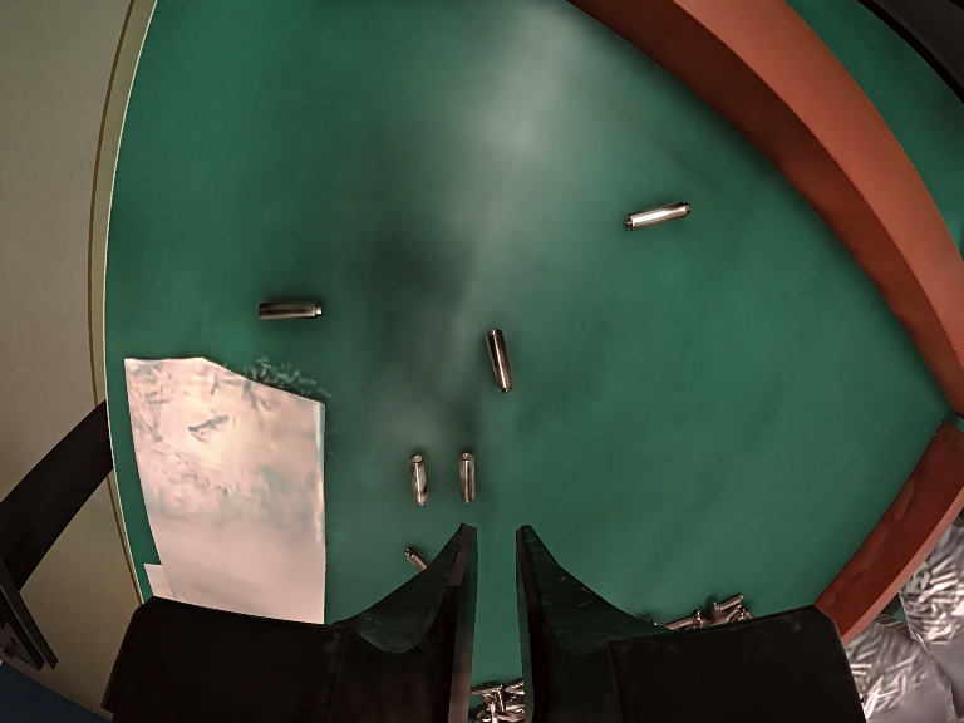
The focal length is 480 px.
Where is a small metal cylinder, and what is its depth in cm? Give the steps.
Pixel: (497, 359)
Opposite edges: (492, 330), (507, 392)
Size in the image = sqrt((507 - 492)**2 + (392 - 330)**2) = 64 px
Actual size ~ 2.1 cm
Distance from the camera = focal length * actual size / size in the image = 480 * 2.1 / 64 = 15.8 cm
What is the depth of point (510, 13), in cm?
11.2
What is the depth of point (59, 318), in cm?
84.5
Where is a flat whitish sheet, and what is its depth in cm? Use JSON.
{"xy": [222, 525], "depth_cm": 17.8}
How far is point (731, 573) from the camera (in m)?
0.218
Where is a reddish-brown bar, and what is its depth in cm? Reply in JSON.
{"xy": [881, 565], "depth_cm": 20.7}
